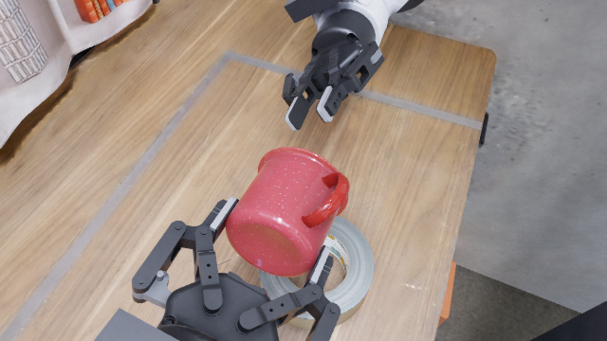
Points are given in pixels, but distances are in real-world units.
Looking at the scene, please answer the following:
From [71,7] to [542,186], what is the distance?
1.09 metres

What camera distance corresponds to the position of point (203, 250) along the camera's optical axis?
297 millimetres

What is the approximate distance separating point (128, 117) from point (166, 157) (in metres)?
0.12

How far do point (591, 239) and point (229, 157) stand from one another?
1008 millimetres

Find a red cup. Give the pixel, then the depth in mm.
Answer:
(272, 229), 306 mm

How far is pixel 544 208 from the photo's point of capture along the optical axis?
1.07 m

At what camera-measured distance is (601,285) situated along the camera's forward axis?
47.28 inches

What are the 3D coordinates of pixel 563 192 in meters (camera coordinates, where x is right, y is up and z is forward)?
(0.643, -0.055, 0.999)

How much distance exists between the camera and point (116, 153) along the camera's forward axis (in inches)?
25.32

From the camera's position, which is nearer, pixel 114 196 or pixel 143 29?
pixel 114 196

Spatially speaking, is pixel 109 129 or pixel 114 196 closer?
pixel 114 196

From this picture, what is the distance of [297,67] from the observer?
768mm

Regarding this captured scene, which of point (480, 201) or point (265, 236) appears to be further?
point (480, 201)

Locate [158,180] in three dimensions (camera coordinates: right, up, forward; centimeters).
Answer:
(-22.0, -1.5, 61.4)

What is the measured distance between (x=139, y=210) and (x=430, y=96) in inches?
20.53

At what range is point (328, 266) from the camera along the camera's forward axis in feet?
1.07

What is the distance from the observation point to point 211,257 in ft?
0.95

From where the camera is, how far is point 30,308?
50.1 cm
